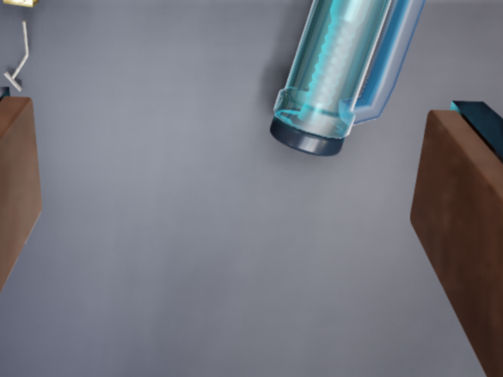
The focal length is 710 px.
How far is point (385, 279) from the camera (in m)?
0.154
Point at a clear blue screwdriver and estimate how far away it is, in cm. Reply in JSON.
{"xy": [315, 110], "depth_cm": 12.1}
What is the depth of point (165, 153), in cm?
14.1
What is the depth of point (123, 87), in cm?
13.5
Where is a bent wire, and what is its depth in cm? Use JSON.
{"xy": [26, 35], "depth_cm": 12.7}
